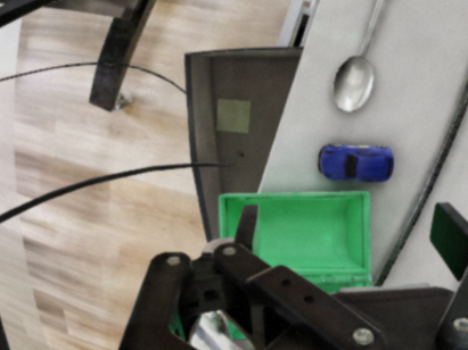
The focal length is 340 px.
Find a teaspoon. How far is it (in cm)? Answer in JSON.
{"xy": [346, 86], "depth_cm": 28.1}
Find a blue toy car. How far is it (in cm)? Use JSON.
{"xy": [356, 158], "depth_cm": 28.8}
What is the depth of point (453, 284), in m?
0.371
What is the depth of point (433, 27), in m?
0.258
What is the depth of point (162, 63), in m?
0.842
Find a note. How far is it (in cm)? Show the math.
Pixel: (231, 121)
Edge pixels: (217, 115), (249, 117)
Apparent size = √((249 − 217)² + (117 − 115)²) = 32 px
Actual size ≈ 4.8 cm
Depth = focal length × actual size ÷ apparent size = 340 × 4.8 ÷ 32 = 51.0 cm
